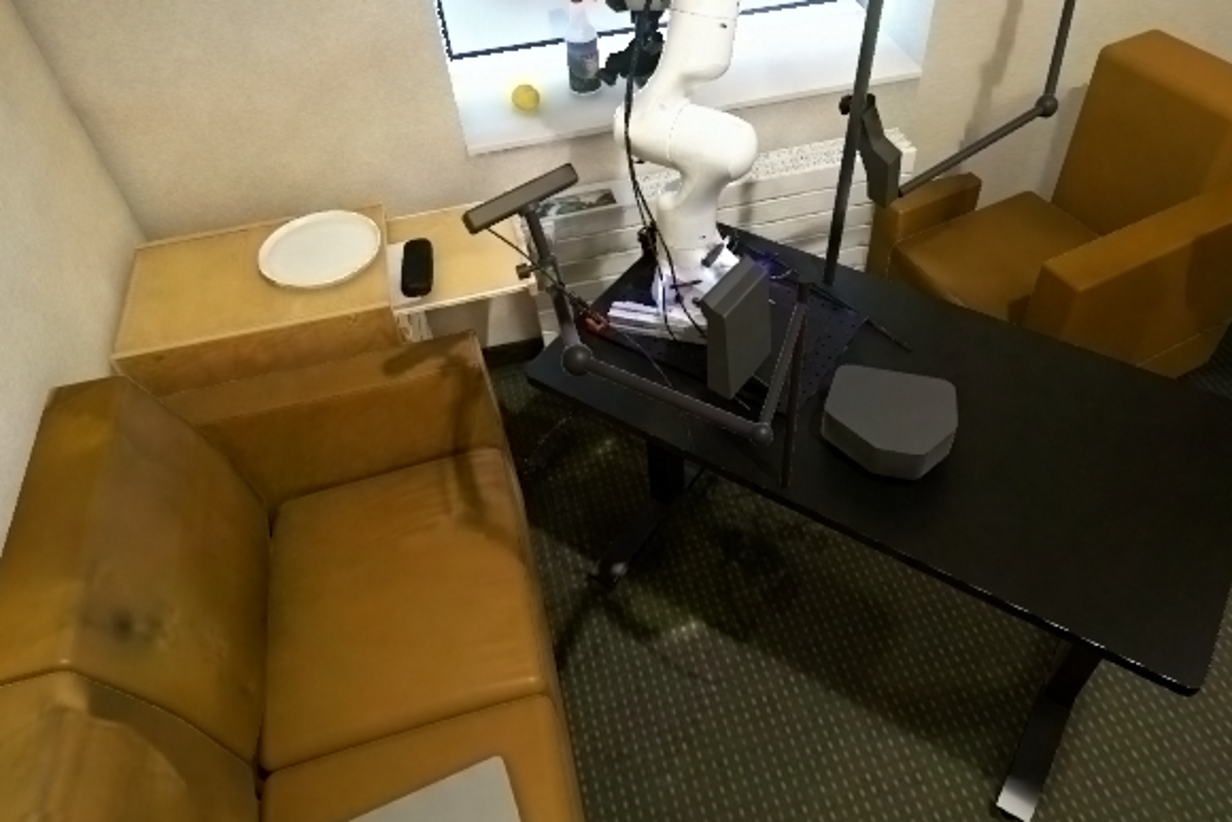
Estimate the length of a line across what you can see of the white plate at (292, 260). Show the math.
Physical size ~ 26.3 cm
Opposite edges: (259, 265), (380, 235)
Size in the image = sqrt((380 - 259)**2 + (265 - 235)**2) = 125 px
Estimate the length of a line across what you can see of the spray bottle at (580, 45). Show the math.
Physical size ~ 22.1 cm
Opposite edges: (576, 4), (587, 95)
Size in the image = sqrt((587 - 576)**2 + (95 - 4)**2) = 92 px
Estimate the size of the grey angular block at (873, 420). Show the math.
Physical size ~ 20.6 cm
Opposite edges: (824, 412), (953, 433)
Size in the image = sqrt((953 - 824)**2 + (433 - 412)**2) = 131 px
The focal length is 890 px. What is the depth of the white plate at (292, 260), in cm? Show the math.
Distance from the camera = focal length * physical size / size in the image = 890 * 26.3 / 125 = 187.3 cm
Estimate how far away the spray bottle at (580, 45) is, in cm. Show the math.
Distance from the camera = focal length * physical size / size in the image = 890 * 22.1 / 92 = 213.8 cm
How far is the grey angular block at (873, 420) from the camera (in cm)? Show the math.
Distance from the camera = focal length * physical size / size in the image = 890 * 20.6 / 131 = 140.0 cm
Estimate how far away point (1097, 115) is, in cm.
226.1
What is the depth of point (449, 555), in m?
1.74
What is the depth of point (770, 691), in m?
2.01
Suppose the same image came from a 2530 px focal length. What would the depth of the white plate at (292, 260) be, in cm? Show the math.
Distance from the camera = focal length * physical size / size in the image = 2530 * 26.3 / 125 = 532.3 cm
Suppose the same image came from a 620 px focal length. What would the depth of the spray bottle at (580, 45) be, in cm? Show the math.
Distance from the camera = focal length * physical size / size in the image = 620 * 22.1 / 92 = 148.9 cm
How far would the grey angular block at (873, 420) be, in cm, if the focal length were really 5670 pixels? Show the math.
Distance from the camera = focal length * physical size / size in the image = 5670 * 20.6 / 131 = 891.6 cm
